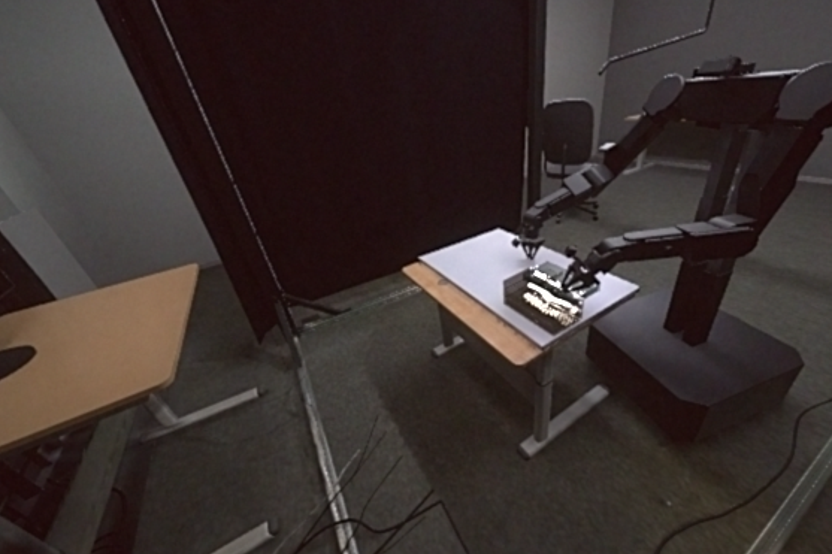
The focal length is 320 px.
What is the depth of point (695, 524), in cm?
103.4
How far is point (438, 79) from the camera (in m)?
2.011
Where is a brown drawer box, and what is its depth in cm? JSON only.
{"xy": [545, 302], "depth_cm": 98.8}
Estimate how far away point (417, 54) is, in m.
1.901
